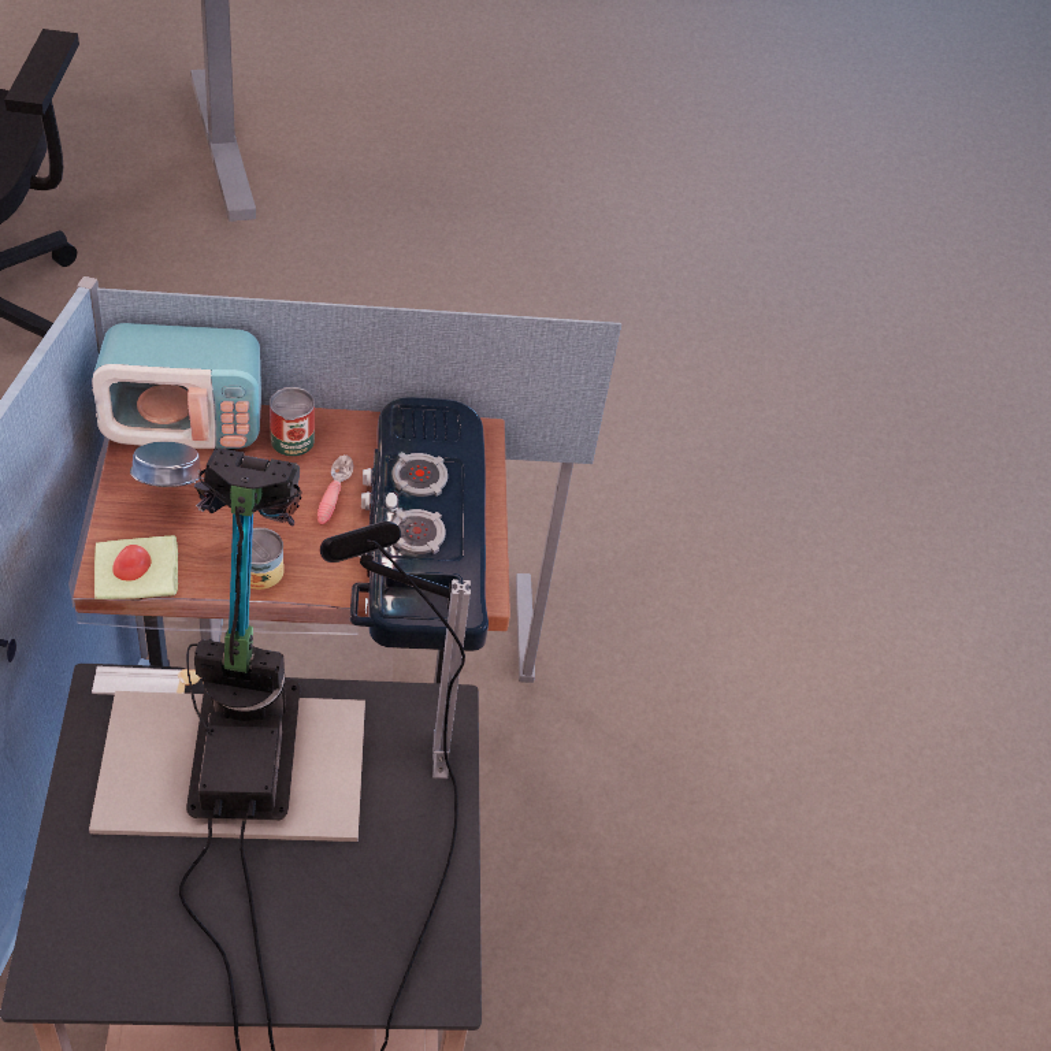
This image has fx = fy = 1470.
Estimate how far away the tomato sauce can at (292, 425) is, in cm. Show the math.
Physical size ≈ 10.1 cm
Edge pixels: (292, 387), (292, 455)
Size in the image = 455 − 387 = 68 px
Depth = focal length × physical size / size in the image = 1470 × 10.1 / 68 = 218.3 cm
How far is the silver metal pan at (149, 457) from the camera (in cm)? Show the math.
Physical size ≈ 8.9 cm
Edge pixels: (133, 464), (199, 464)
Size in the image = 199 − 133 = 66 px
Depth = focal length × physical size / size in the image = 1470 × 8.9 / 66 = 198.2 cm
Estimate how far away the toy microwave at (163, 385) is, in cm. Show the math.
Physical size ≈ 23.7 cm
Edge pixels: (91, 382), (261, 391)
Size in the image = √((261 − 91)² + (391 − 382)²) = 170 px
Depth = focal length × physical size / size in the image = 1470 × 23.7 / 170 = 204.9 cm
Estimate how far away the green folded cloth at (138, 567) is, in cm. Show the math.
Physical size ≈ 11.1 cm
Edge pixels: (94, 567), (177, 567)
Size in the image = 177 − 94 = 83 px
Depth = focal length × physical size / size in the image = 1470 × 11.1 / 83 = 196.6 cm
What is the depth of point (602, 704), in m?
2.844
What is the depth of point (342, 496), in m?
2.160
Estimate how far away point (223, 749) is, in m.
1.781
